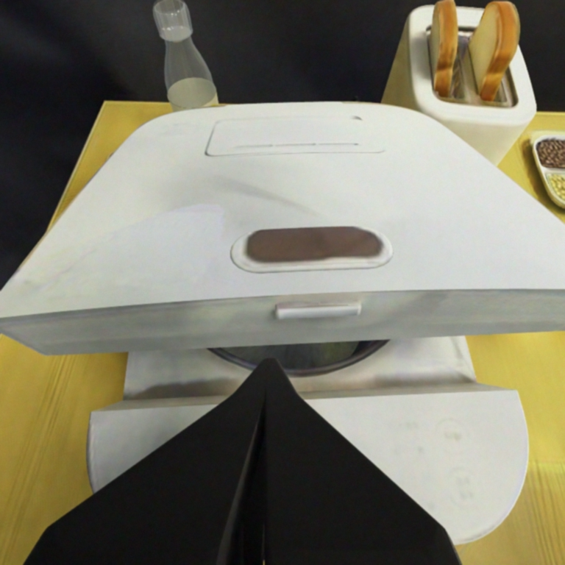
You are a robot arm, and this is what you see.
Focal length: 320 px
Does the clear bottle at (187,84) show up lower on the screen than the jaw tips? No
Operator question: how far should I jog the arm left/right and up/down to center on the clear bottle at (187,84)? Left by 5 in, up by 6 in
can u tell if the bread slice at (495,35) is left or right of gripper Right
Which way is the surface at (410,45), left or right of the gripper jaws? Right
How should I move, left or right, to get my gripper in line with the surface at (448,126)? Right
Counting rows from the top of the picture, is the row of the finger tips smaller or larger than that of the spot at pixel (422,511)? Smaller
